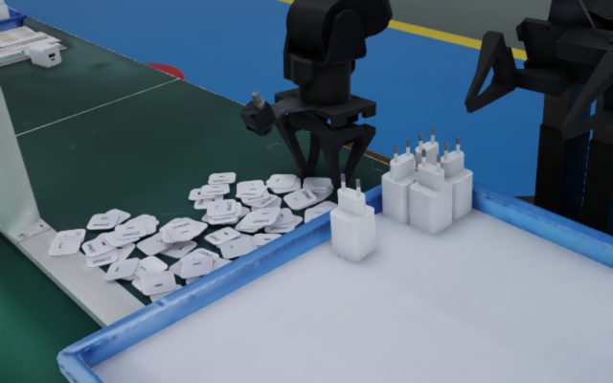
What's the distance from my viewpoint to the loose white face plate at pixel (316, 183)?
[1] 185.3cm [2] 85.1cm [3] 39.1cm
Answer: [2]
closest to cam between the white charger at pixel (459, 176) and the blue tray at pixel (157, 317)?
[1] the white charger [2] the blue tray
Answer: [2]
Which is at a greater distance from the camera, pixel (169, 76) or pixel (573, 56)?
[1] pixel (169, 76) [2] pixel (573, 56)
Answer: [1]
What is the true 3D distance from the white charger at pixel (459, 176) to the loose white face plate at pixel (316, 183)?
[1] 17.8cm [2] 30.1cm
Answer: [1]
